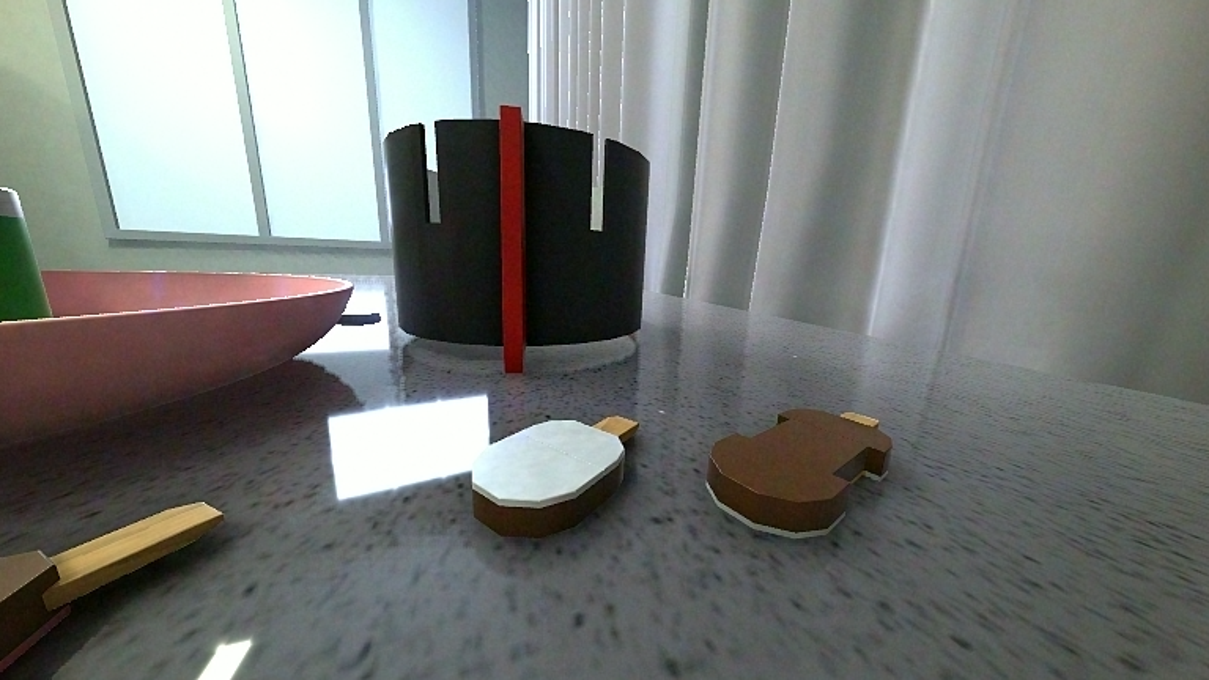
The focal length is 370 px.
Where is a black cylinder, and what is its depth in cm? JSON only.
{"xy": [547, 268], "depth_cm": 17.3}
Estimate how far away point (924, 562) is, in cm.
6.4
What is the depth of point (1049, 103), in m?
0.208
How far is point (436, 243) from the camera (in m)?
0.172
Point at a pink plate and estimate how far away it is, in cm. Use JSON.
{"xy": [126, 339], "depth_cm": 8.1}
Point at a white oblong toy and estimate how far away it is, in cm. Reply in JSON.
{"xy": [573, 476], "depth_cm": 7.1}
